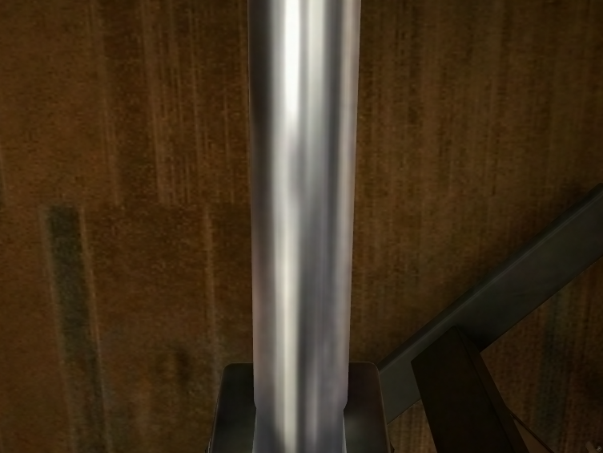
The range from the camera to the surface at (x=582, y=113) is 91.8 cm.
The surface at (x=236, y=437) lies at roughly 10.7 cm from the camera.
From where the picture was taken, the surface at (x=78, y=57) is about 90.2 cm away.
